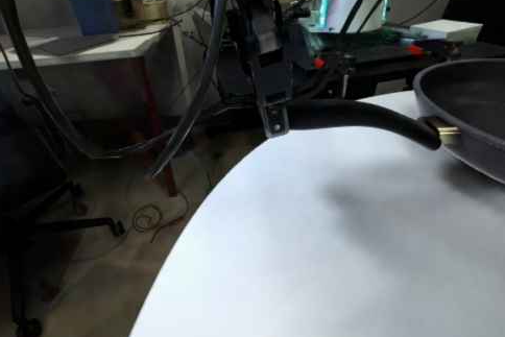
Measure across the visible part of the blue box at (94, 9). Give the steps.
Actual size ≈ 15.9 cm
Opposite edges: (76, 15), (112, 5)
Size in the image = √((112 - 76)² + (15 - 5)²) = 37 px
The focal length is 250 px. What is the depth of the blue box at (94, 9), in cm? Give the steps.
Depth = focal length × actual size / size in the image = 250 × 15.9 / 37 = 107.4 cm
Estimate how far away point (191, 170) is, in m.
1.484
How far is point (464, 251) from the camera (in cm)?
21.0
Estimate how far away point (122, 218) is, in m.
1.227
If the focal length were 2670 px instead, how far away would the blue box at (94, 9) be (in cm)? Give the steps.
Depth = focal length × actual size / size in the image = 2670 × 15.9 / 37 = 1147.4 cm
